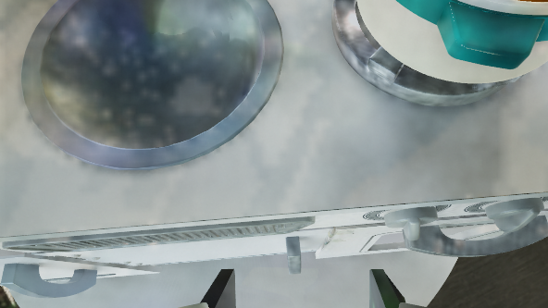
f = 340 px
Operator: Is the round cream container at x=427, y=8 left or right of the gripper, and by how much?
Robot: Approximately 52 mm right.
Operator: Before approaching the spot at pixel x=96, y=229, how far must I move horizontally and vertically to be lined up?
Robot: It needs 109 mm left and 15 mm up.
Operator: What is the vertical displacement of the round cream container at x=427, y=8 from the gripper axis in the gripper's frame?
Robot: Around 120 mm up, I think.
